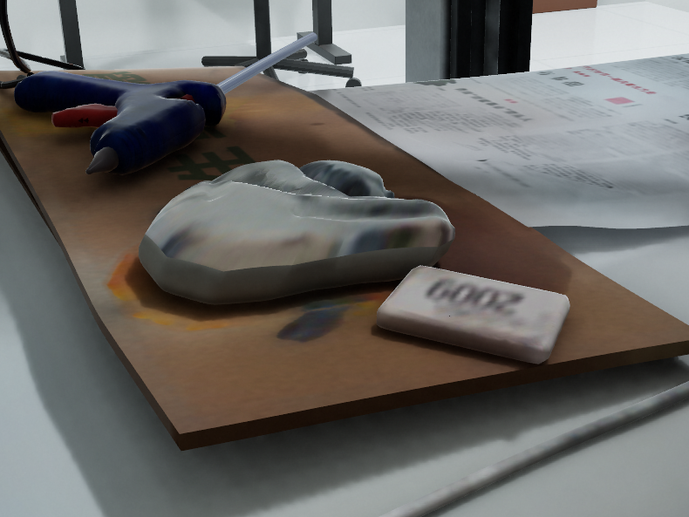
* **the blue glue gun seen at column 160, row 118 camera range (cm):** 47
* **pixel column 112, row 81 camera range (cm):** 52
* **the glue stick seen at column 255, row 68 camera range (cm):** 61
